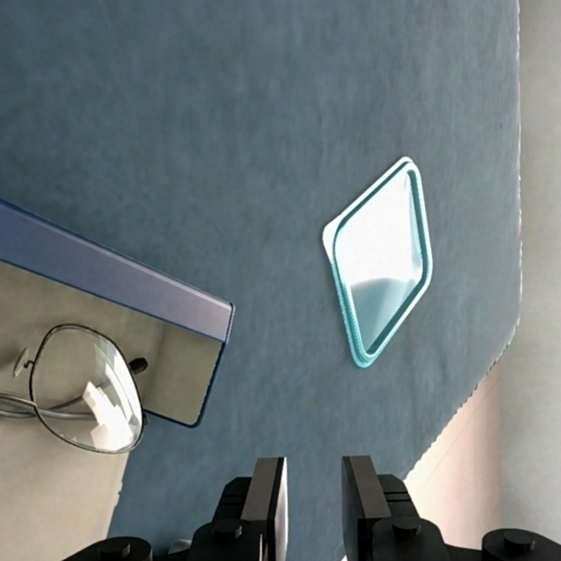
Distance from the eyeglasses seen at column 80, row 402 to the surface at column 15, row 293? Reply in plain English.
Somewhere around 4.4 cm.
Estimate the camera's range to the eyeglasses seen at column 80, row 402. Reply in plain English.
Depth: 21.9 cm.
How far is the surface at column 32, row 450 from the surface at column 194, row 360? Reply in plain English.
Around 7.0 cm, point to point.
